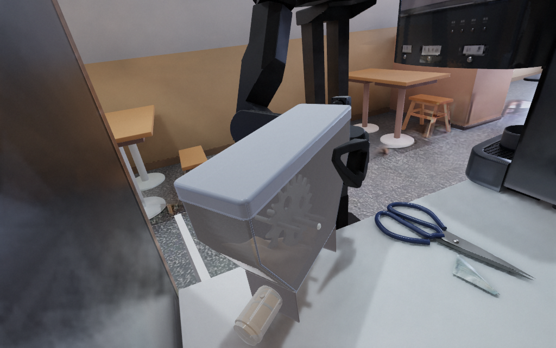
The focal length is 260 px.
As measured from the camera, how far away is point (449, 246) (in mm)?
386

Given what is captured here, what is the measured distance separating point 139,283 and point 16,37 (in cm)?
19.7

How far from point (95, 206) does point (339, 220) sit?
105.4cm

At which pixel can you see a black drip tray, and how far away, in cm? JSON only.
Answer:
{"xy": [489, 172], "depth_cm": 50.0}

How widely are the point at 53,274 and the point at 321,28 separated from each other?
0.86 metres

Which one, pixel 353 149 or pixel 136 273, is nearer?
pixel 136 273

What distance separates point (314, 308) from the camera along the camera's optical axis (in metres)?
0.33

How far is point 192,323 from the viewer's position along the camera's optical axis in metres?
0.33

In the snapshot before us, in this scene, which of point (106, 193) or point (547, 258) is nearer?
point (106, 193)

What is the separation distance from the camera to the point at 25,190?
4.57 inches

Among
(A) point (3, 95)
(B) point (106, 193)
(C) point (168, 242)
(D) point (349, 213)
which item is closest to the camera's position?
(A) point (3, 95)

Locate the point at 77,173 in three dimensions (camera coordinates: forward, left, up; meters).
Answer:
(0.174, 0.134, 0.000)

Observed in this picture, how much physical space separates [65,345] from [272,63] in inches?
23.75

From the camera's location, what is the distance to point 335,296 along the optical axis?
0.34m

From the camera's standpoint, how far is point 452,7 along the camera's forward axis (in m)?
0.43

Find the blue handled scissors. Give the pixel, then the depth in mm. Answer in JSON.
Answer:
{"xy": [493, 261], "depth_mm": 354}

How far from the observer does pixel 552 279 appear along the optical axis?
1.072 feet

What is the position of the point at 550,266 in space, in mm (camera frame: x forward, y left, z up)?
(343, -360, -123)

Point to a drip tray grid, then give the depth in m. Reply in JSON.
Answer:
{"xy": [499, 151], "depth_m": 0.521}

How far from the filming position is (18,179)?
113 mm
